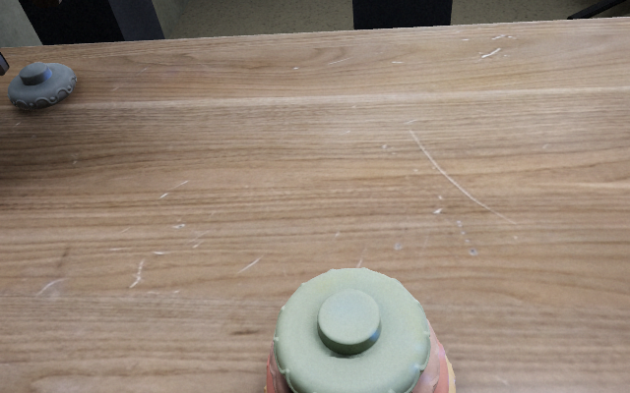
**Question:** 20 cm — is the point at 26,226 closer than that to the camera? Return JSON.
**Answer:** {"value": false}

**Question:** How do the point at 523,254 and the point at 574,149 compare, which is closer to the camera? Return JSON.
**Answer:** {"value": "point at 523,254"}

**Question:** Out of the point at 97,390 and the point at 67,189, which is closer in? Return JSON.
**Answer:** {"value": "point at 97,390"}

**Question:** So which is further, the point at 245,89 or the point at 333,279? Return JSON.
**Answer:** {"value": "point at 245,89"}

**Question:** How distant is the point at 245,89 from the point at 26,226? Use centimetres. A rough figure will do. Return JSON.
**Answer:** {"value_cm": 21}

